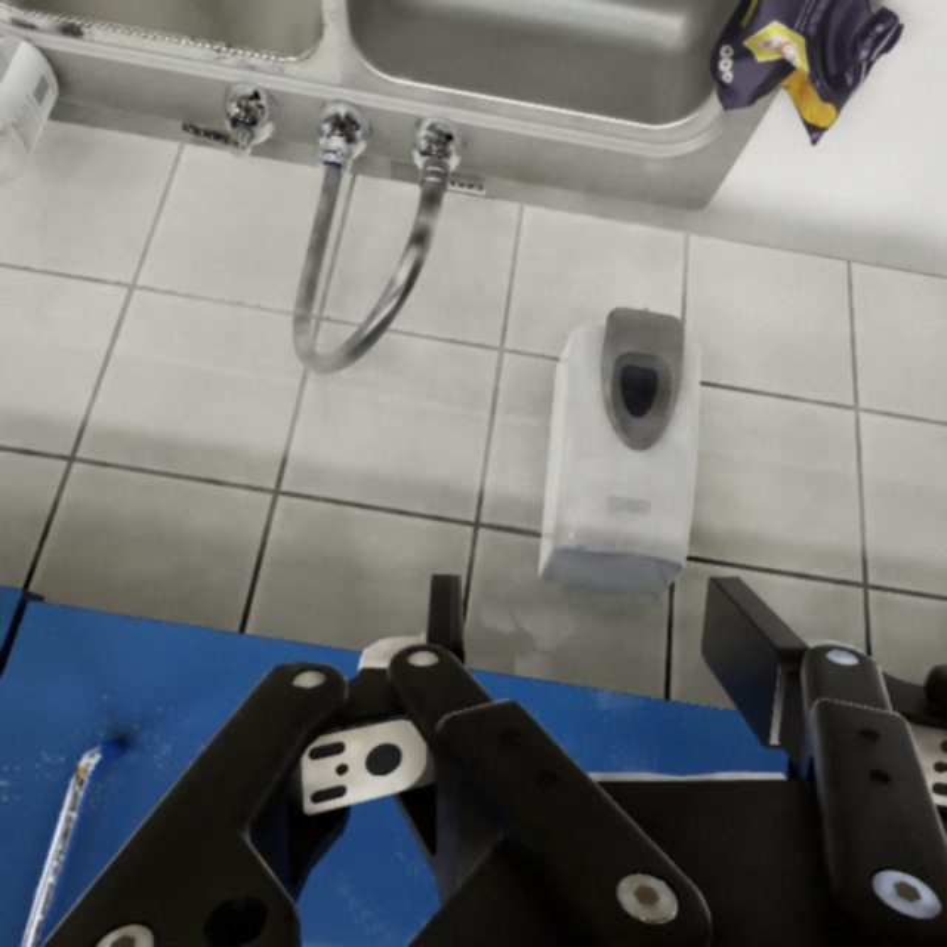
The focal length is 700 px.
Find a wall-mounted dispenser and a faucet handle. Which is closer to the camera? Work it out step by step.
Wall-mounted dispenser: pixel (647, 372), depth: about 64.6 cm
Faucet handle: pixel (243, 139), depth: about 71.7 cm
Comparison: 64.6 < 71.7
Closer: wall-mounted dispenser
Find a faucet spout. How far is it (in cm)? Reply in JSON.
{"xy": [302, 336], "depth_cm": 64.0}
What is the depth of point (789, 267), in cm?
83.6
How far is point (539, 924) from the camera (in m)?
0.07
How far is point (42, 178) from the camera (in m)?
0.78
